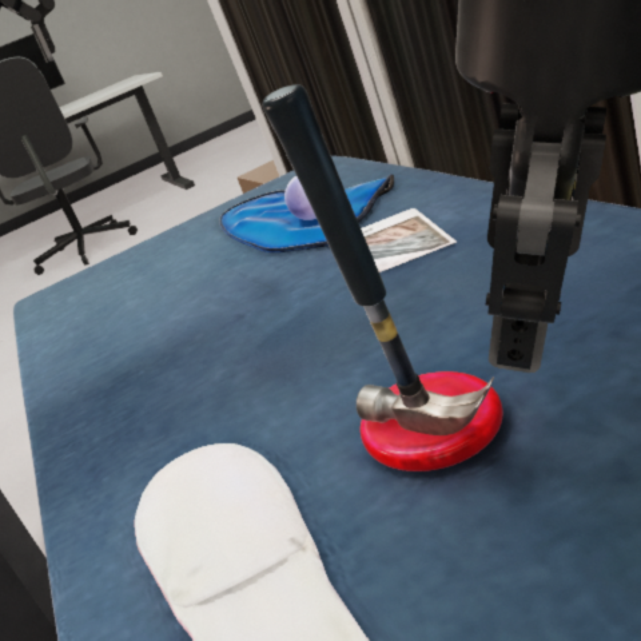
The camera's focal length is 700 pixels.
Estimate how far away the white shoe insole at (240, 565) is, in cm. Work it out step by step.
Actual size ≈ 9.4 cm
Edges: (168, 604), (308, 530)
Size in pixels = √((308 - 168)² + (604 - 530)²) = 158 px
Distance = focal length × actual size / size in pixels = 700 × 9.4 / 158 = 41.6 cm
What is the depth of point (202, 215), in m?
1.175
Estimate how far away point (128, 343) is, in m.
0.807
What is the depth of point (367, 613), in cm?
37.1
